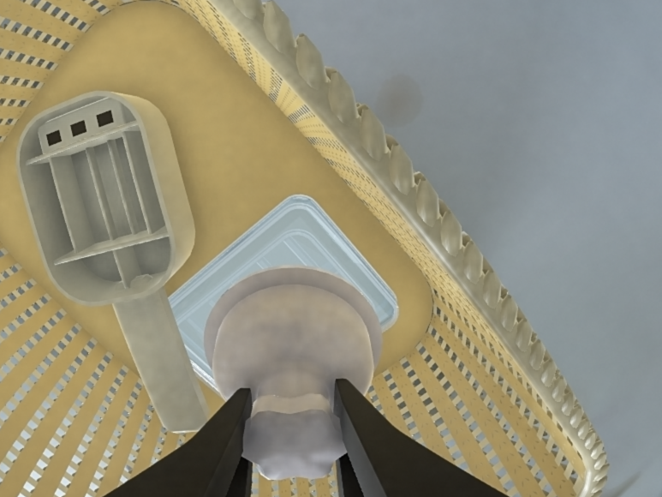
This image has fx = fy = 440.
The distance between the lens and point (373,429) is 7 cm.
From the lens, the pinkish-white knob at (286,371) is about 10 cm away.
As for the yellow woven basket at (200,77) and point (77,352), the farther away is point (77,352).
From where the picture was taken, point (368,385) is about 12 cm away.
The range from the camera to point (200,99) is 12 cm.
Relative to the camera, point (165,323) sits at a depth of 12 cm.
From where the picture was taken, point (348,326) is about 11 cm away.
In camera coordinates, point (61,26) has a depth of 10 cm.
